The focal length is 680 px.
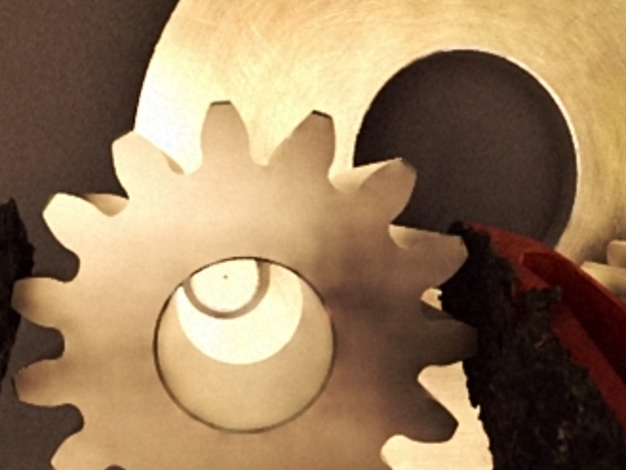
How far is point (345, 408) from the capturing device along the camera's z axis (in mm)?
59

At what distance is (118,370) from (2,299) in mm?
12

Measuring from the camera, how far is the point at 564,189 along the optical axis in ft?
0.483

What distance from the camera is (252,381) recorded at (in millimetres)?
74

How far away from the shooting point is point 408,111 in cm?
14.3

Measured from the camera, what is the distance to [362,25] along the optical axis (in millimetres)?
132

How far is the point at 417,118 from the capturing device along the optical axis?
0.143 meters

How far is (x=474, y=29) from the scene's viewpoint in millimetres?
136

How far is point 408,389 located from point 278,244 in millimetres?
17

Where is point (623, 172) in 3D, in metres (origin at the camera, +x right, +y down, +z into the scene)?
(0.070, -0.013, 0.142)

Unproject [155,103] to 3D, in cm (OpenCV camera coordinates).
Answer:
(-3.0, -2.5, 12.7)

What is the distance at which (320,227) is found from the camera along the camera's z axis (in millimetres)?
58

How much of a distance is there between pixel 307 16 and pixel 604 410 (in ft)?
0.355
